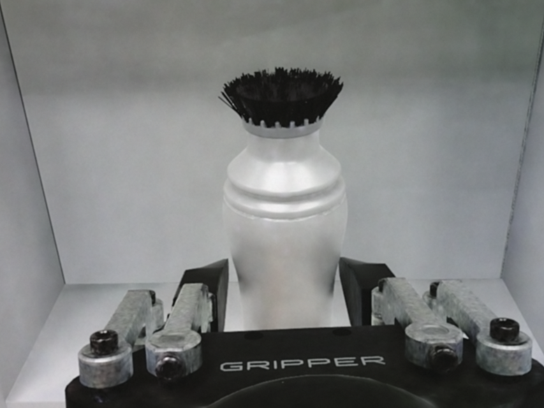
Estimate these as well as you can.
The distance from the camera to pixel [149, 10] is 0.30 m.
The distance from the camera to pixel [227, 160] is 0.33 m.
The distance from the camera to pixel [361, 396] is 0.09 m.
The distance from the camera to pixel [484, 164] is 0.33 m.
